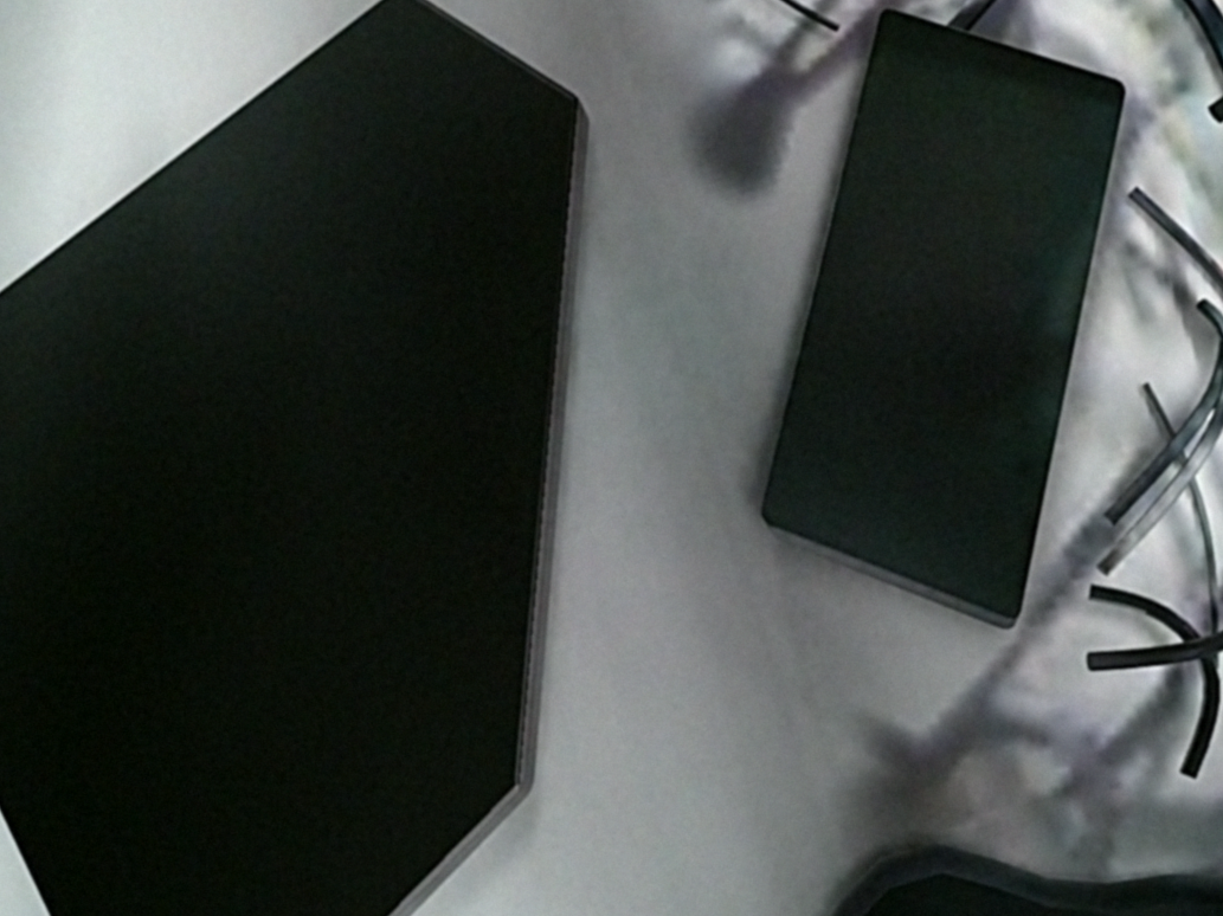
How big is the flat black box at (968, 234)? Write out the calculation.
Actual size ~ 15.1 cm
Edge pixels: (885, 582), (1014, 46)
Size in the image = sqrt((1014 - 885)**2 + (582 - 46)**2) = 551 px
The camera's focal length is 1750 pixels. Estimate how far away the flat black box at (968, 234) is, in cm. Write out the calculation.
Depth = focal length * actual size / size in the image = 1750 * 15.1 / 551 = 48.0 cm
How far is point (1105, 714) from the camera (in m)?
0.455
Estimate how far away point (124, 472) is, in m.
0.499
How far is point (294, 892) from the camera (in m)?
0.460
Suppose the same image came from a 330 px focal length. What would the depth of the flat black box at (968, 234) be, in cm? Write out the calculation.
Depth = focal length * actual size / size in the image = 330 * 15.1 / 551 = 9.0 cm
